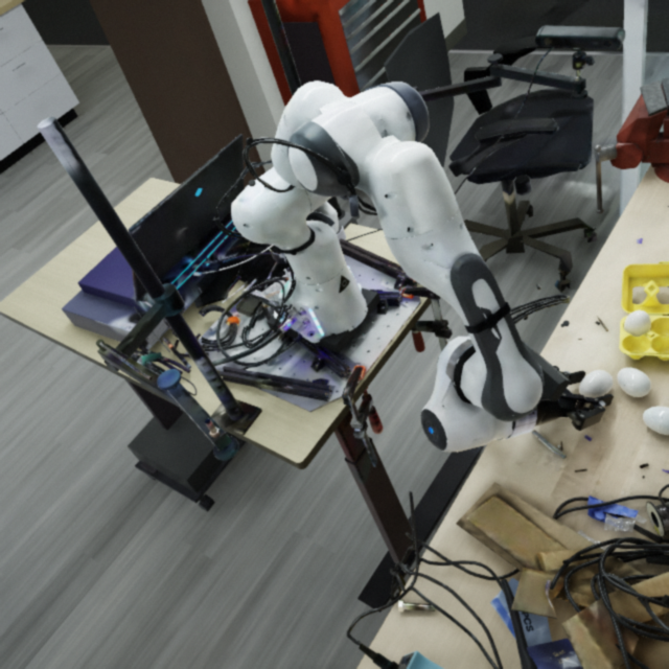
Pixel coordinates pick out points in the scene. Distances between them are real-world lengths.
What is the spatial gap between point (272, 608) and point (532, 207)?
6.621 feet

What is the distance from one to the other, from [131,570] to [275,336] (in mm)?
1304

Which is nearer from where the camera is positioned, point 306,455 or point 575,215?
point 306,455

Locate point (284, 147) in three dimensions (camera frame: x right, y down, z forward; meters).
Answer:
(-0.078, -0.294, 1.052)

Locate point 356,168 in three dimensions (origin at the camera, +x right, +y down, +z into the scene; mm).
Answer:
(30, -223, 899)

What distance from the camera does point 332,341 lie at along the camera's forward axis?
56.29 inches

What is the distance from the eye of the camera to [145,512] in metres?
2.481

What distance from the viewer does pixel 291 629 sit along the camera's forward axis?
2024 millimetres

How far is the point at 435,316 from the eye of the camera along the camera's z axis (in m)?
1.536

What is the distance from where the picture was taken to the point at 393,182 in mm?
875

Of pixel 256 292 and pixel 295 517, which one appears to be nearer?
pixel 256 292

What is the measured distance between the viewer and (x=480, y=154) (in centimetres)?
237.0

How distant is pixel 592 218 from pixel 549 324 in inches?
25.37

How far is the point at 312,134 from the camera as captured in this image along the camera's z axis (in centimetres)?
89.3

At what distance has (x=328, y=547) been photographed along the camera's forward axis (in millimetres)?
2177

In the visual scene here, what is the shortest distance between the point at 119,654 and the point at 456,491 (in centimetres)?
118.9

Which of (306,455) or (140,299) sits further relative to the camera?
(140,299)
